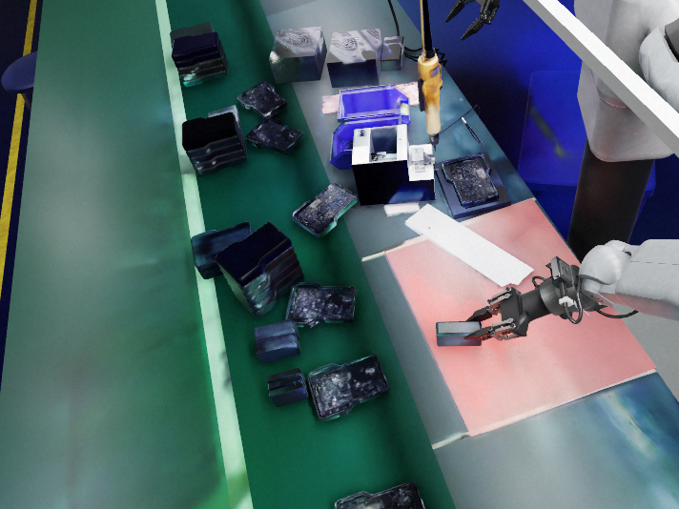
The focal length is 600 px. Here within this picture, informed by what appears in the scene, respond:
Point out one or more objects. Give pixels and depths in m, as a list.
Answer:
- battery pack (456, 334): 1.126 m
- dark board (257, 98): 1.773 m
- grey box (356, 69): 1.710 m
- shell (203, 128): 1.566 m

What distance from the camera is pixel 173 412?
120.7 cm

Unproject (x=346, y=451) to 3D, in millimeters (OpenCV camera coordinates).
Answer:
(13, 361, 1096)

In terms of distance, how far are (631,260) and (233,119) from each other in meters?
1.058

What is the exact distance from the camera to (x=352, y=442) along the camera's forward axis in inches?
43.46

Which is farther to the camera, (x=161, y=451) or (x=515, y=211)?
(x=515, y=211)

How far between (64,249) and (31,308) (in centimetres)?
18.2

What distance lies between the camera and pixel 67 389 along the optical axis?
4.216ft

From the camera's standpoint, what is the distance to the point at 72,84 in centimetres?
204.6

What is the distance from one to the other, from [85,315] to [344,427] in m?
0.692

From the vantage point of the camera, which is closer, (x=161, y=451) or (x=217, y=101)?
(x=161, y=451)

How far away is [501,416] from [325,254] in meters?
0.532

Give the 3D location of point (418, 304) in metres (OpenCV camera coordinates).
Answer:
(0.165, 0.105, 1.259)

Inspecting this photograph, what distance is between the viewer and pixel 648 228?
2.175 meters

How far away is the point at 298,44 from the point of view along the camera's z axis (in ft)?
5.875

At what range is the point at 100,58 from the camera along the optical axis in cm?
211.8

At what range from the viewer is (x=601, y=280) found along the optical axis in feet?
3.025

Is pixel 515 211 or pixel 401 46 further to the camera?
pixel 401 46
